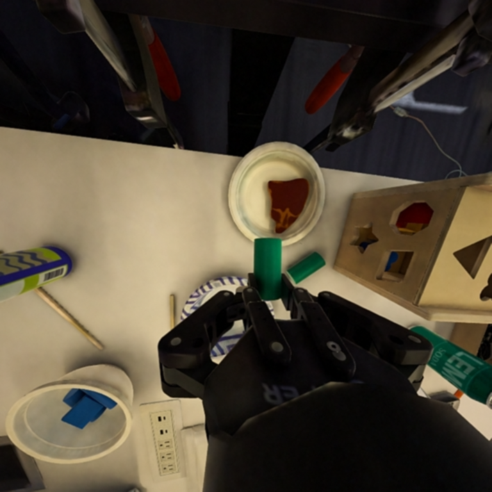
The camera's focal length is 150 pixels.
the spray bottle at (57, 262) depth ... 20.5 centimeters
lateral correction for the spray bottle ... Left
up-down alignment to the spray bottle, tool frame ... Up: 0.6 centimeters
